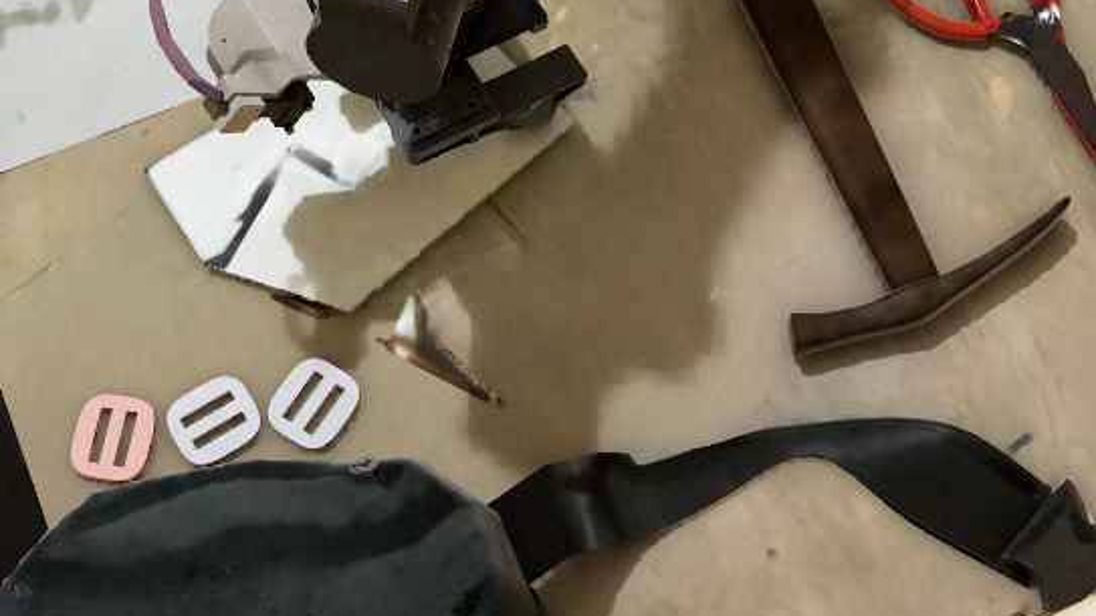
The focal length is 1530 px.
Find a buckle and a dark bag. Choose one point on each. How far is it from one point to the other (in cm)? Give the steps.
Buckle: pixel (206, 457), depth: about 77.9 cm
Dark bag: pixel (241, 578), depth: about 62.3 cm
Difference in the image plane: about 7.0 cm
Depth difference = 77.9 - 62.3 = 15.6 cm
Distance = sqrt(difference in the image plane^2 + depth difference^2) = sqrt(7.0^2 + 15.6^2) = 17.1 cm
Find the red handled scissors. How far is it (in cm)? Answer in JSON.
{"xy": [1066, 91], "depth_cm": 84.1}
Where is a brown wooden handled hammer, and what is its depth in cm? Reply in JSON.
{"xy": [901, 257], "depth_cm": 80.1}
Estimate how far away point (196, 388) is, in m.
0.790
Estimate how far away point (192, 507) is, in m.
0.638
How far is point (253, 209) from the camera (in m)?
0.817
